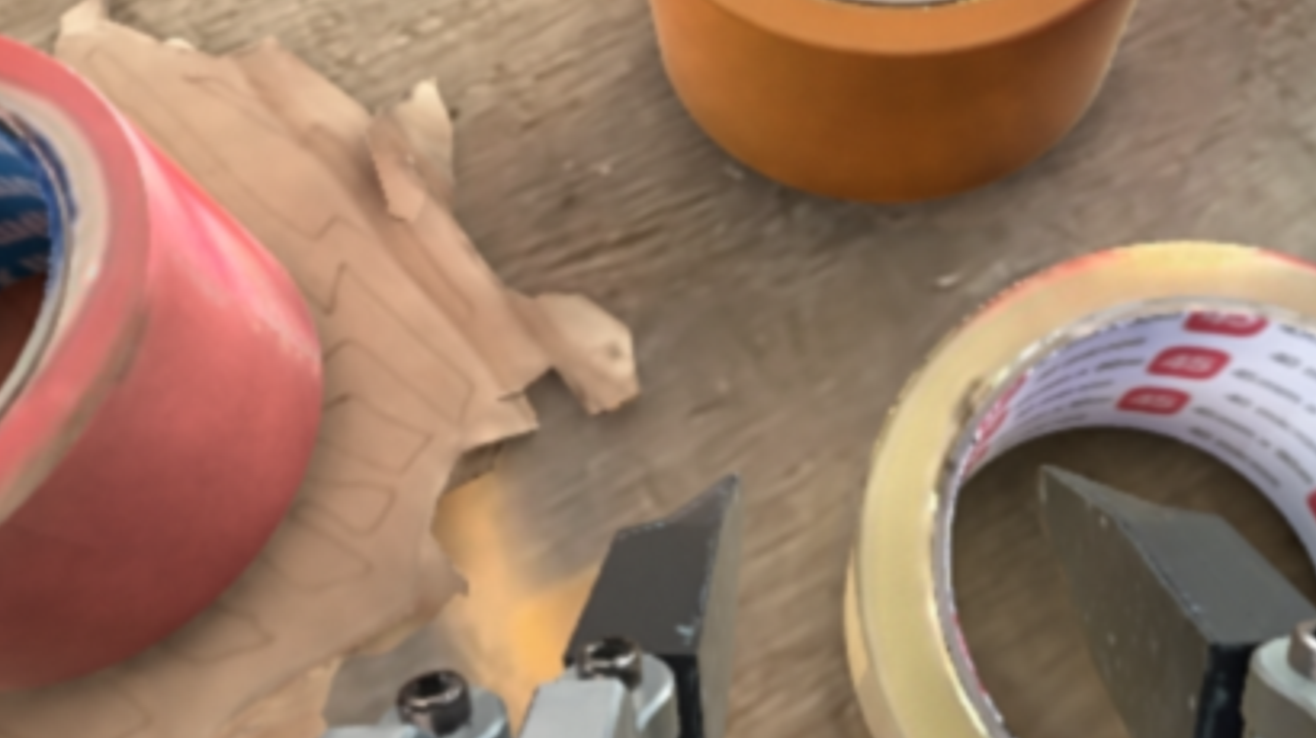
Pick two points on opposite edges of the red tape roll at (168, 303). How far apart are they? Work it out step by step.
Real size ~ 10.2 cm
Opposite edges: (43, 54), (43, 686)
Size in pixels = 686 - 54 = 632 px
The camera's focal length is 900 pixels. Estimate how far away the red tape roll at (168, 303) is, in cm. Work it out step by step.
Depth = focal length * real size / size in pixels = 900 * 10.2 / 632 = 14.5 cm
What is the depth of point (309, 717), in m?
0.16
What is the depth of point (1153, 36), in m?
0.20
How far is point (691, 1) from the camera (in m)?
0.16
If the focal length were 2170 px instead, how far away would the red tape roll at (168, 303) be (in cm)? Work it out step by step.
Depth = focal length * real size / size in pixels = 2170 * 10.2 / 632 = 35.0 cm
